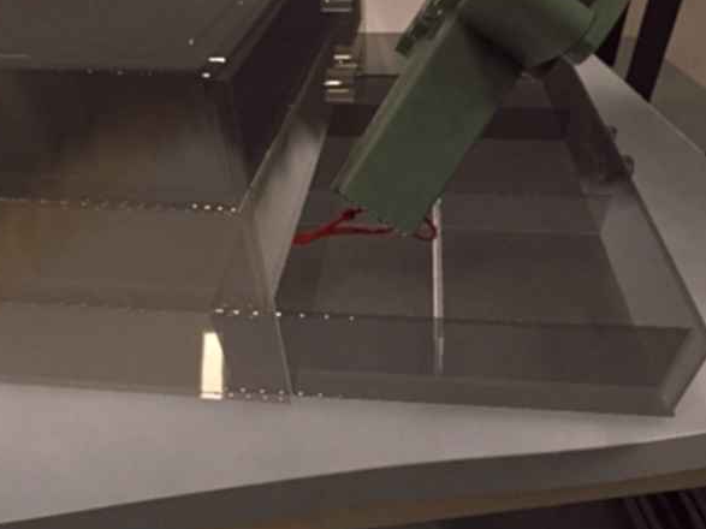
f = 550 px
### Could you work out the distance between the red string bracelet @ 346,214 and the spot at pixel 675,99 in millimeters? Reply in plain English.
It's about 1893 mm.

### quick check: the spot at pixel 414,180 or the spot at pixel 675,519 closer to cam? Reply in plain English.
The spot at pixel 414,180, by the look of it.

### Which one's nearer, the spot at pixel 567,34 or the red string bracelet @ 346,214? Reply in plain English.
The spot at pixel 567,34 is in front.

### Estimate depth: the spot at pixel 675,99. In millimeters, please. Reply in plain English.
1669 mm from the camera.

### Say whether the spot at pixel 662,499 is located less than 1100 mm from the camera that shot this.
Yes

